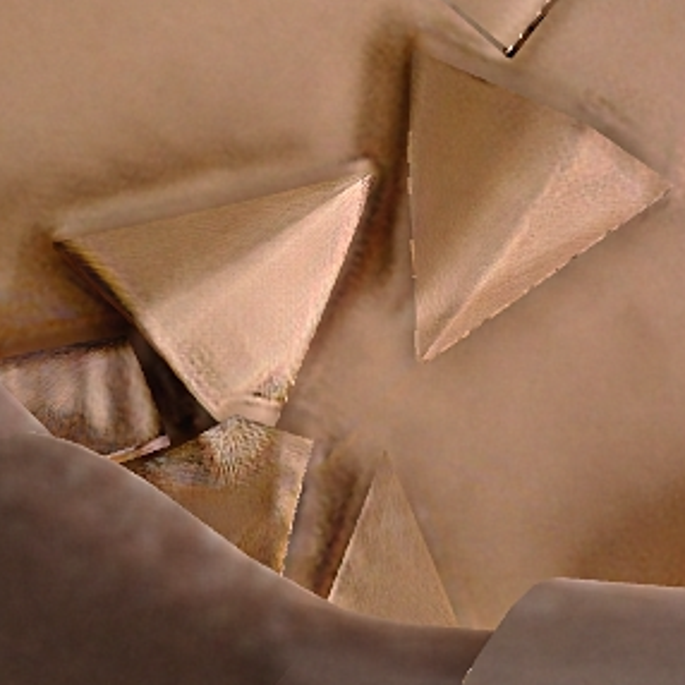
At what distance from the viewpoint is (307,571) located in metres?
1.124

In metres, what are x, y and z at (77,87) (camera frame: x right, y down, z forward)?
(-0.049, -0.047, 1.139)

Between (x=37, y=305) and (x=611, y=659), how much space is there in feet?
0.958

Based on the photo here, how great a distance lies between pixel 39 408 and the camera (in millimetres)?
1119

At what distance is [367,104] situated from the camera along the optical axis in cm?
114.5

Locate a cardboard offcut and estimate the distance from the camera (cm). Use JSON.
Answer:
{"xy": [489, 164], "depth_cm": 113.9}

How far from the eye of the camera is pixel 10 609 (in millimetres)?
881

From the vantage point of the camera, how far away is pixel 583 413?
1138 millimetres

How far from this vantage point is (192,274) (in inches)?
44.27

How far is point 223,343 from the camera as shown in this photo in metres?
1.123

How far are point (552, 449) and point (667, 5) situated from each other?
0.291 feet

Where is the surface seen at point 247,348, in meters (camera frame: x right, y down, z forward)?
(-0.017, 0.001, 1.125)

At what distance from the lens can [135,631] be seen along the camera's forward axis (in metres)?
0.883
